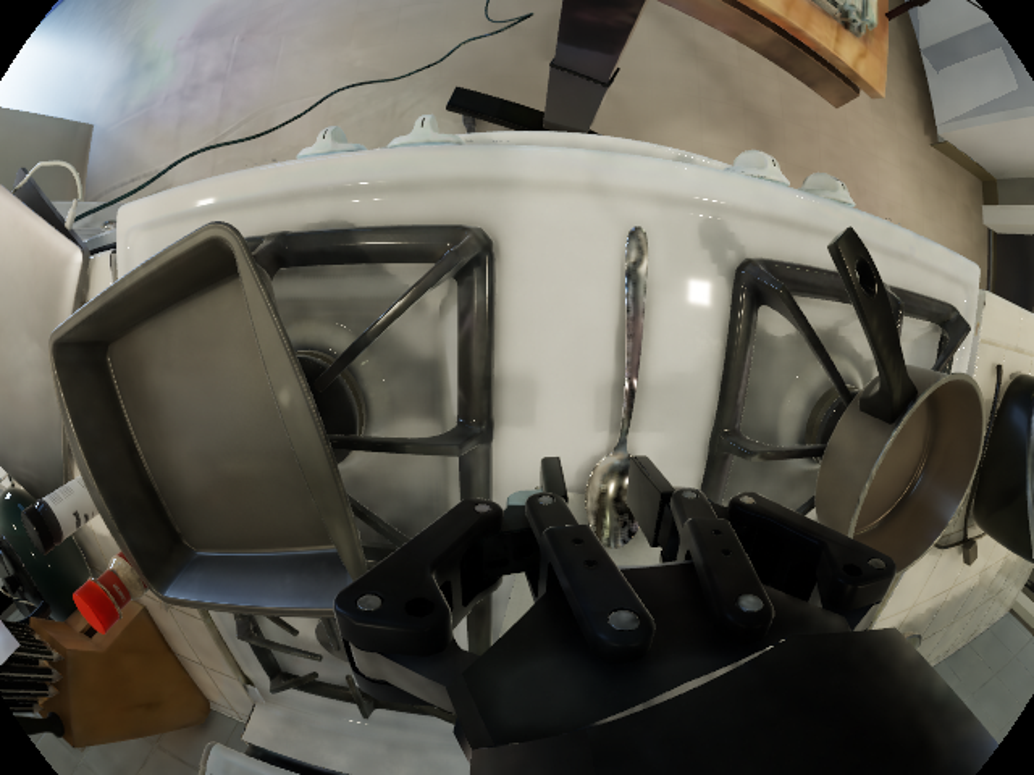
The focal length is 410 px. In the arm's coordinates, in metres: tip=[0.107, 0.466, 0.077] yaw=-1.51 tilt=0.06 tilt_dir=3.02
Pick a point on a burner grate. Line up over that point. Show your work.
Burner grate: at (312, 249)
Spot straight below the gripper: (571, 412)
Offset right in the image ~ -0.152 m
Offset up in the image ~ 0.096 m
Image right, in the arm's axes = (cos(yaw), sin(yaw)) = (cos(-1.51), sin(-1.51)) = (0.061, -0.998)
Image up, in the arm's axes = (-sin(yaw), cos(yaw)) = (0.998, 0.061)
Move = offset right * image right + offset up * image up = -0.152 * (0.061, -0.998) + 0.096 * (0.998, 0.061) = (0.087, 0.158) m
New position = tip + move = (0.107, 0.466) + (0.087, 0.158) = (0.194, 0.624) m
Length of the move = sqrt(0.087**2 + 0.158**2) = 0.180 m
Lined up before the move (within 0.02 m)? 0.180 >= 0.02, so no
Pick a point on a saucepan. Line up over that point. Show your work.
Saucepan: at (884, 465)
Spot straight below the gripper: (571, 412)
Offset right in the image ~ 0.249 m
Offset up in the image ~ -0.030 m
Image right, in the arm's axes = (cos(yaw), sin(yaw)) = (cos(-1.51), sin(-1.51)) = (0.061, -0.998)
Image up, in the arm's axes = (-sin(yaw), cos(yaw)) = (0.998, 0.061)
Move = offset right * image right + offset up * image up = 0.249 * (0.061, -0.998) + (-0.030) * (0.998, 0.061) = (-0.015, -0.250) m
New position = tip + move = (0.107, 0.466) + (-0.015, -0.250) = (0.092, 0.216) m
Length of the move = sqrt((-0.015)**2 + (-0.250)**2) = 0.250 m
Lined up before the move (within 0.02 m)? 0.250 >= 0.02, so no
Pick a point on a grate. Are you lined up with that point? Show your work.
Grate: at (267, 661)
Spot straight below the gripper: (571, 412)
Offset right in the image ~ -0.299 m
Offset up in the image ~ -0.306 m
Image right, in the arm's axes = (cos(yaw), sin(yaw)) = (cos(-1.51), sin(-1.51)) = (0.061, -0.998)
Image up, in the arm's axes = (-sin(yaw), cos(yaw)) = (0.998, 0.061)
Move = offset right * image right + offset up * image up = -0.299 * (0.061, -0.998) + (-0.306) * (0.998, 0.061) = (-0.324, 0.280) m
New position = tip + move = (0.107, 0.466) + (-0.324, 0.280) = (-0.217, 0.746) m
Length of the move = sqrt((-0.324)**2 + 0.280**2) = 0.428 m
Lined up (within 0.02 m)? 0.428 >= 0.02, so no
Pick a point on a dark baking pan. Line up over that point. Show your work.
Dark baking pan: at (160, 418)
Spot straight below the gripper: (571, 412)
Offset right in the image ~ -0.283 m
Offset up in the image ~ -0.007 m
Image right, in the arm's axes = (cos(yaw), sin(yaw)) = (cos(-1.51), sin(-1.51)) = (0.061, -0.998)
Image up, in the arm's axes = (-sin(yaw), cos(yaw)) = (0.998, 0.061)
Move = offset right * image right + offset up * image up = -0.283 * (0.061, -0.998) + (-0.007) * (0.998, 0.061) = (-0.024, 0.282) m
New position = tip + move = (0.107, 0.466) + (-0.024, 0.282) = (0.083, 0.748) m
Length of the move = sqrt((-0.024)**2 + 0.282**2) = 0.283 m
Lined up before the move (within 0.02 m)? 0.283 >= 0.02, so no
